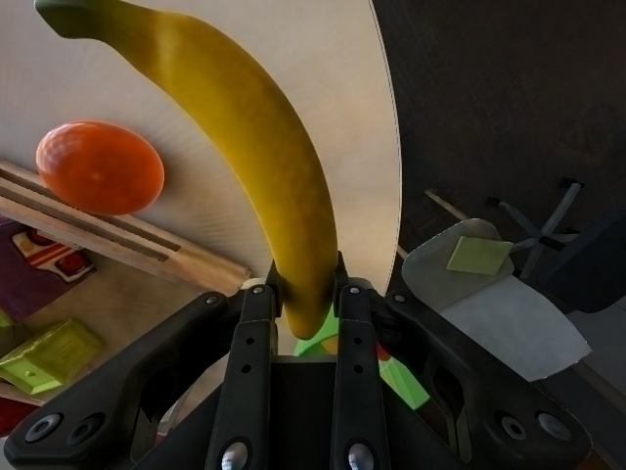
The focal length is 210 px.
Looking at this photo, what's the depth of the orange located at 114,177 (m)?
0.145 m.
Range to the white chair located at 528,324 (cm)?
87.5 cm.
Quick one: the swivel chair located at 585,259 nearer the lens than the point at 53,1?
No.
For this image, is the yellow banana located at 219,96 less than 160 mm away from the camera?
Yes.
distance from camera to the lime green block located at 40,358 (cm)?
23.7 cm.
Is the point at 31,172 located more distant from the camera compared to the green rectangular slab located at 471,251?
No.
